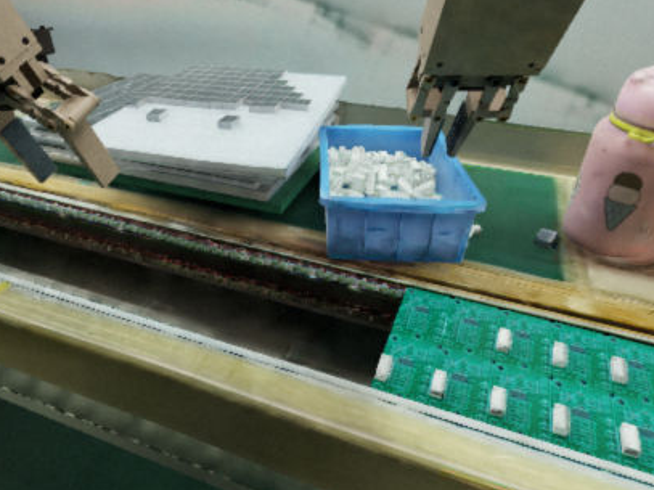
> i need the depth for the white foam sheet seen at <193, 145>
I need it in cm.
49.4 centimeters.
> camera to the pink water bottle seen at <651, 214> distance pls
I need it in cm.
47.2 centimeters.
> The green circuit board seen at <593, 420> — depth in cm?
36.2 centimeters.
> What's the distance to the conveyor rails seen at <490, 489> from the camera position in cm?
30.6 centimeters.
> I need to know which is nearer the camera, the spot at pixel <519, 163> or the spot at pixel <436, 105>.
The spot at pixel <436, 105>.
